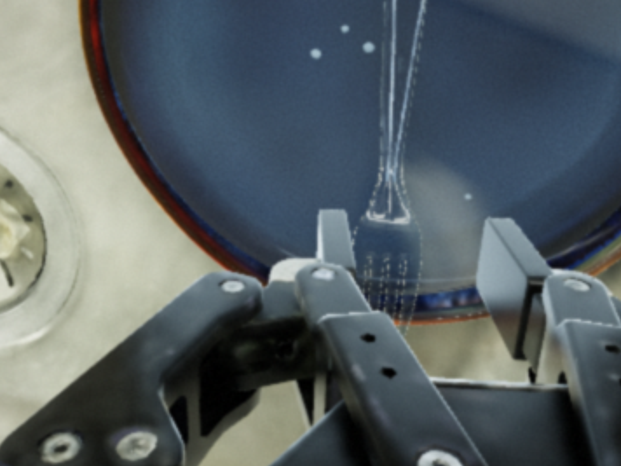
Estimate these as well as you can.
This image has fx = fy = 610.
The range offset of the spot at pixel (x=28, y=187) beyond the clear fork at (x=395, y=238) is 4.1 centimetres.
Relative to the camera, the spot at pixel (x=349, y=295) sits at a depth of 11.7 centimetres.
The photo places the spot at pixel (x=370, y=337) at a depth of 9.8 centimetres.
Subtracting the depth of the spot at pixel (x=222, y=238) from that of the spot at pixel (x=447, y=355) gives 4.8 centimetres.
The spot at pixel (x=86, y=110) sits 24.0 centimetres from the camera.
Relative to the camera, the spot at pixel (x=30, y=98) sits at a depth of 23.8 centimetres.
